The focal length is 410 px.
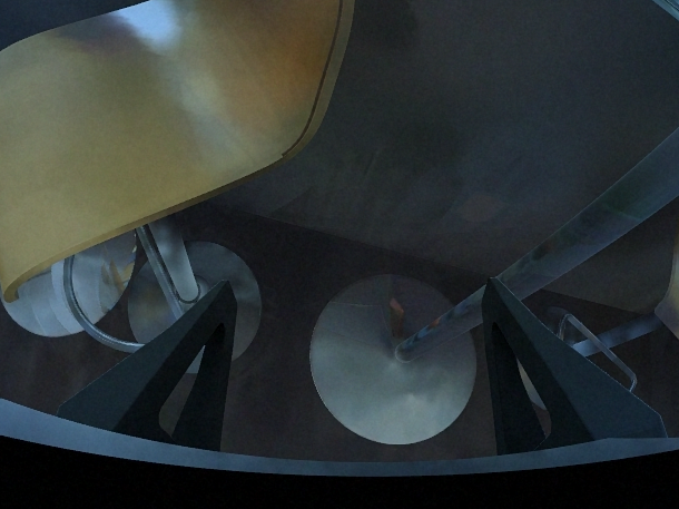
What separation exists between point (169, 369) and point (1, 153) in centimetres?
38.6

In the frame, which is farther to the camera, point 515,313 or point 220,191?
point 220,191

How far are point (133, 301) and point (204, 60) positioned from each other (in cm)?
78.2

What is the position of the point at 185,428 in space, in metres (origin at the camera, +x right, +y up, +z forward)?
(-0.052, -0.057, 0.120)

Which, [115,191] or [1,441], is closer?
[1,441]

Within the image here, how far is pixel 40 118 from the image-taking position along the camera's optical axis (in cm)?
32.7

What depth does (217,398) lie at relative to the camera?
126mm

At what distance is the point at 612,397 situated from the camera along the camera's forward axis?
69 mm

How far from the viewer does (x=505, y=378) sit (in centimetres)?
11.6

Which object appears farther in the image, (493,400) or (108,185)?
(108,185)

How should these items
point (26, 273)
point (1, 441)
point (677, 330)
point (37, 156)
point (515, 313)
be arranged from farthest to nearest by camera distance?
1. point (677, 330)
2. point (37, 156)
3. point (26, 273)
4. point (515, 313)
5. point (1, 441)

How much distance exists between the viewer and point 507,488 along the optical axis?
19mm

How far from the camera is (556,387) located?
0.08 meters

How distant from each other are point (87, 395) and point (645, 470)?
101 millimetres

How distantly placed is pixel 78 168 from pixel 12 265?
10.7 centimetres

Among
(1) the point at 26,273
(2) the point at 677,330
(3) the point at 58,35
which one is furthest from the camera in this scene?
(2) the point at 677,330

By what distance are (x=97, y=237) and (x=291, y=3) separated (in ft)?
0.92

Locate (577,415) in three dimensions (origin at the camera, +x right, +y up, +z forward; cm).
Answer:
(4.7, -3.3, 6.7)

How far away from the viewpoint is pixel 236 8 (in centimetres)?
40.4

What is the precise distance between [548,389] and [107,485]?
0.291ft

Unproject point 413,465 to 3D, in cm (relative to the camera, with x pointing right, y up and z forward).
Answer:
(0.4, -1.1, 1.9)

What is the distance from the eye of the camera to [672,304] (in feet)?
1.87

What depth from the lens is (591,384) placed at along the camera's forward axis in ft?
0.24
